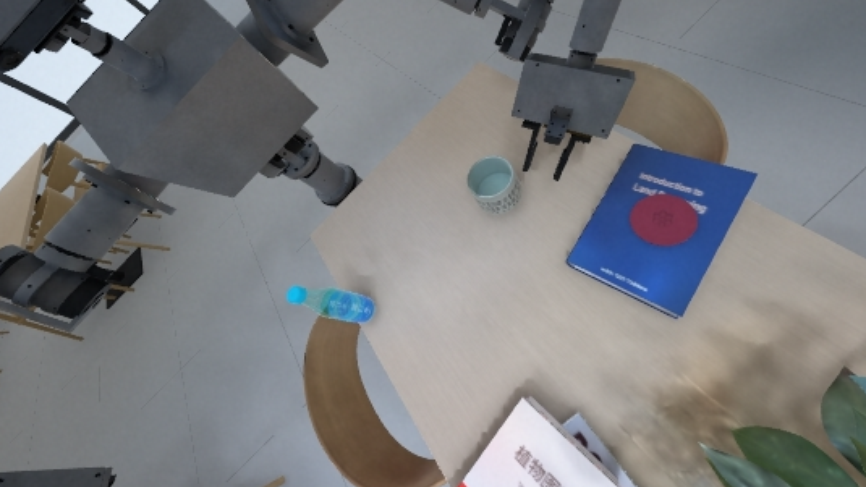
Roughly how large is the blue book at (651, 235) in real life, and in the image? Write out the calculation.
True span: about 25.7 cm
Edge pixels: (622, 292), (693, 157)
Span in the image = sqrt((693 - 622)^2 + (292 - 157)^2) = 153 px
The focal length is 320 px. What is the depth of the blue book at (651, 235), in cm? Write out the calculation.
Depth = focal length * true span / span in the image = 320 * 25.7 / 153 = 53.8 cm
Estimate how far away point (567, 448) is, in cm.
42.9
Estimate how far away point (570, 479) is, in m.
0.42
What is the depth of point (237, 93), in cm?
55.9
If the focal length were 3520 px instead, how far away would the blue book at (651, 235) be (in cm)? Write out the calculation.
Depth = focal length * true span / span in the image = 3520 * 25.7 / 153 = 591.3 cm
